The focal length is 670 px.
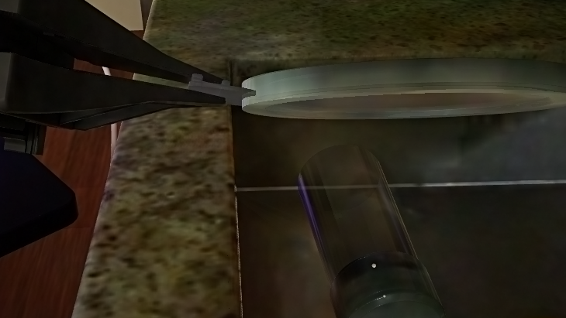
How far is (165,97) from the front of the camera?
0.301 metres

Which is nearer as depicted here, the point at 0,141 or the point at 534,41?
the point at 534,41

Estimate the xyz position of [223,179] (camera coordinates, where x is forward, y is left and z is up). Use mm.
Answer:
(452, 40, -14)

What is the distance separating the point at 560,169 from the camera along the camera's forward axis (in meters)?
0.710

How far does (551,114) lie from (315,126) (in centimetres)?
23.3

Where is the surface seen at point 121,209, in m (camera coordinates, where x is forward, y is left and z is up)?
(0.423, 0.103, -0.032)

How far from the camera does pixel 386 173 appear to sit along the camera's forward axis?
2.291ft

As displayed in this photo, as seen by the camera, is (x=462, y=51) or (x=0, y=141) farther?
(x=0, y=141)

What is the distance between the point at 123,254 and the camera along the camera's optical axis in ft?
1.271

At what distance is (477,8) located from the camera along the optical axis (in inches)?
28.32

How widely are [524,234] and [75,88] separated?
1.629 feet

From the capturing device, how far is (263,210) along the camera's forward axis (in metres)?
0.669

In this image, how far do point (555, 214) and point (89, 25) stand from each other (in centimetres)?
53.8

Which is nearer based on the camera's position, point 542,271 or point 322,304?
point 322,304

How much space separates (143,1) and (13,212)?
52.16 inches

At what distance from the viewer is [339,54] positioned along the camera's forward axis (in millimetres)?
625

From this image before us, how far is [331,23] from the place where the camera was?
2.240ft
